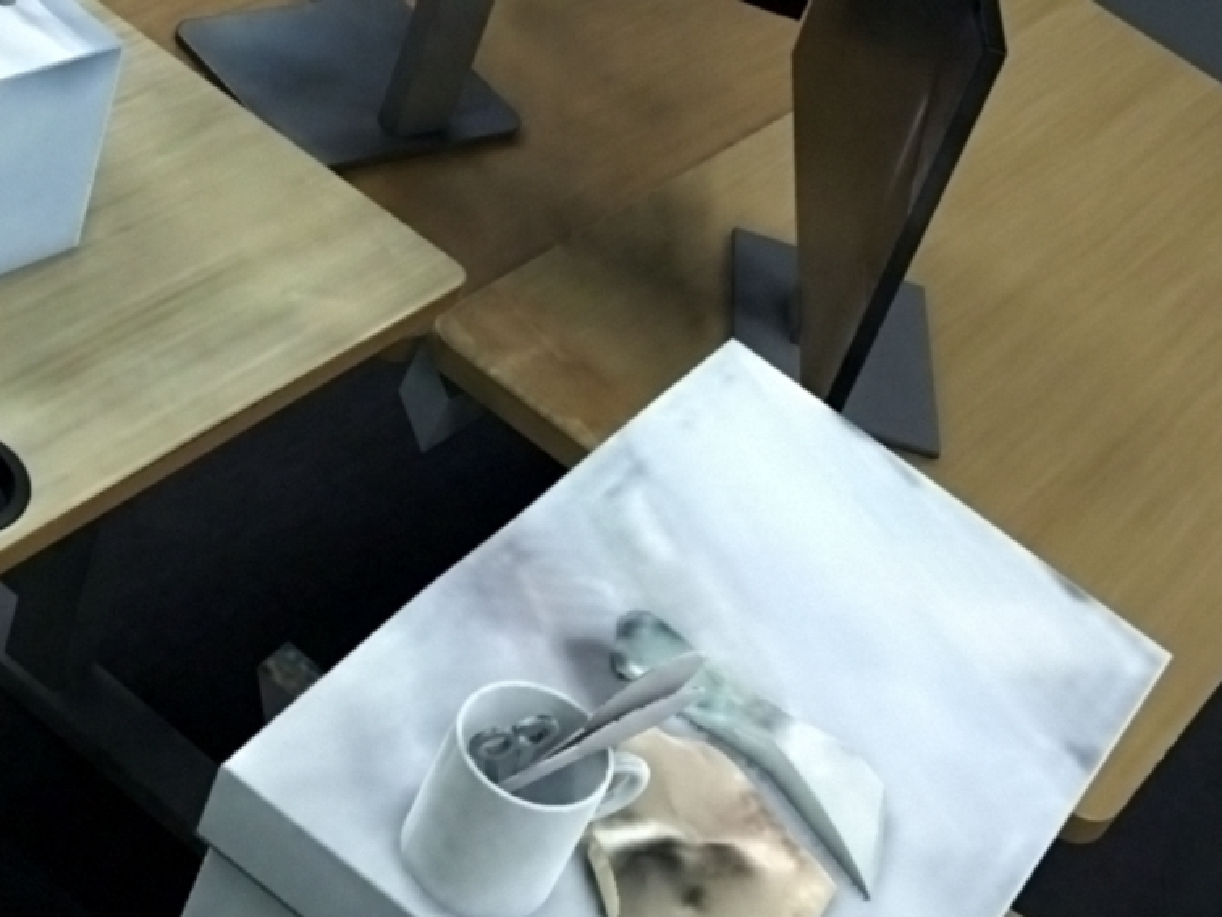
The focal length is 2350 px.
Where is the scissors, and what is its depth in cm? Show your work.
Location: (521, 764)
Edge pixels: (483, 759), (557, 726)
Size in pixels = √((557 − 483)² + (759 − 726)²) = 81 px
Real size ≈ 3.4 cm
Depth = focal length × real size ÷ size in pixels = 2350 × 3.4 ÷ 81 = 98.6 cm
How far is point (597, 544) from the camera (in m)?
1.217
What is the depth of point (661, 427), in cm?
130.3
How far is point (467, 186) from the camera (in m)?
1.902
